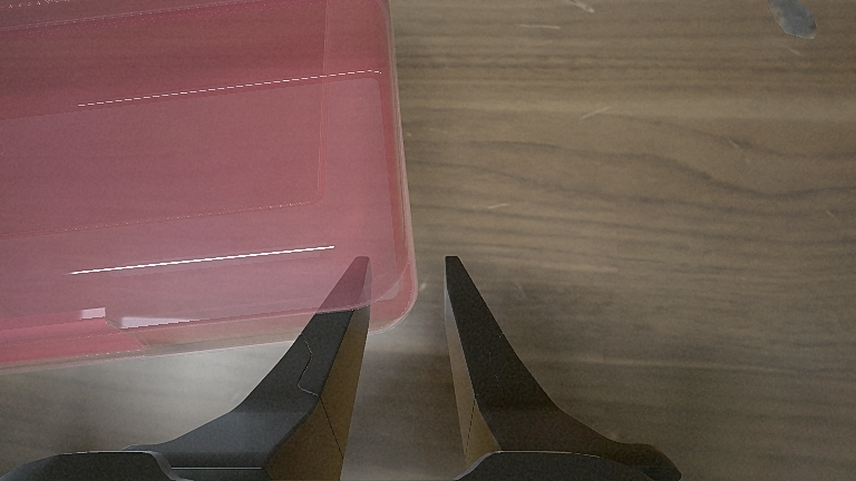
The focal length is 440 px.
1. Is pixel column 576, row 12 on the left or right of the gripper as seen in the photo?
right
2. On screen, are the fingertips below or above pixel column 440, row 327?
above
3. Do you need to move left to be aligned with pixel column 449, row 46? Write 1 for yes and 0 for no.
0
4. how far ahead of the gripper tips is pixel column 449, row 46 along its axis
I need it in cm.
roughly 11.0cm
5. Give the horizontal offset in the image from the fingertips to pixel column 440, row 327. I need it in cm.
1.2cm right
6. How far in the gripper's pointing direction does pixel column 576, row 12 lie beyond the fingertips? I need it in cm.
roughly 12.1cm
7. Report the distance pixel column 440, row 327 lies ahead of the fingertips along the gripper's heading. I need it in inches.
roughly 0.4in
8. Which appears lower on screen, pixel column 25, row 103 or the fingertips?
the fingertips
